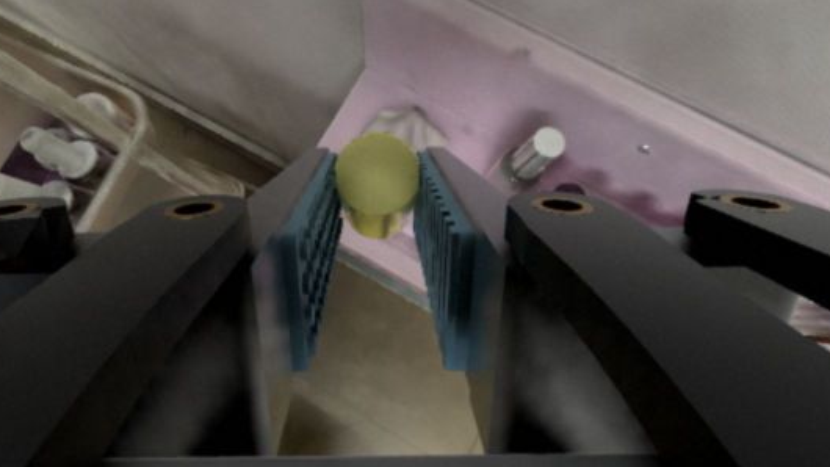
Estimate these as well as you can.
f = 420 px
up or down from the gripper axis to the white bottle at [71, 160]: down
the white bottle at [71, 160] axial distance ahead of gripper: 21.4 cm
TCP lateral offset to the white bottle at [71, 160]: left: 23.4 cm
